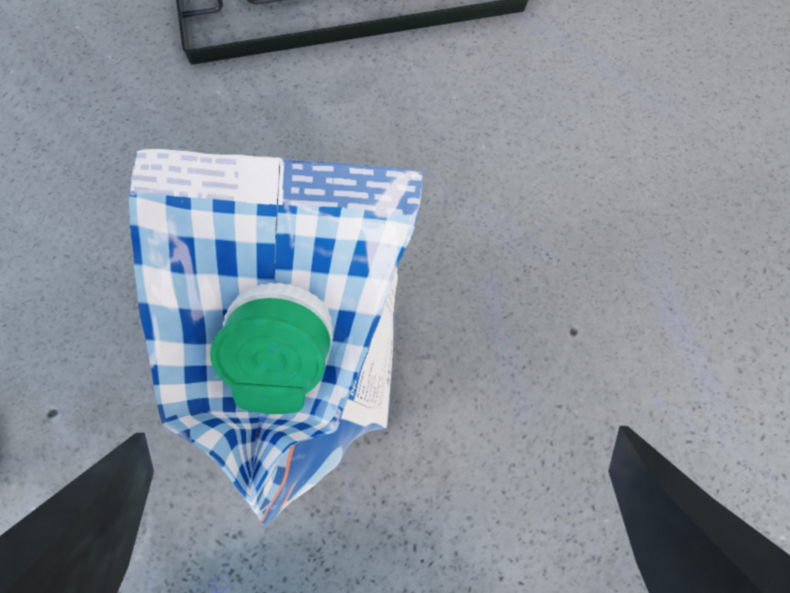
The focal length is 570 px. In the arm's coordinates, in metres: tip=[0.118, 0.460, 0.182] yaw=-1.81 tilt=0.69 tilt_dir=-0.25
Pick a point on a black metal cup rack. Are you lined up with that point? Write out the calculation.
Black metal cup rack: pixel (373, 27)
Where the gripper would land if lowered straight down: (373, 428)
Gap right in the image ≈ 0.000 m
Gap up in the image ≈ 0.249 m
Image right, in the arm's axes = (cos(yaw), sin(yaw)) = (cos(-1.81), sin(-1.81)) = (-0.237, -0.972)
Image up, in the arm's axes = (-sin(yaw), cos(yaw)) = (0.972, -0.237)
Move = gap right * image right + gap up * image up = 0.000 * (-0.237, -0.972) + 0.249 * (0.972, -0.237) = (0.242, -0.059) m
Goal = tip + move = (0.118, 0.460) + (0.242, -0.059) = (0.360, 0.401) m
Length of the move = sqrt(0.242^2 + (-0.059)^2) = 0.249 m
Lined up (within 0.02 m)? 0.249 >= 0.02, so no
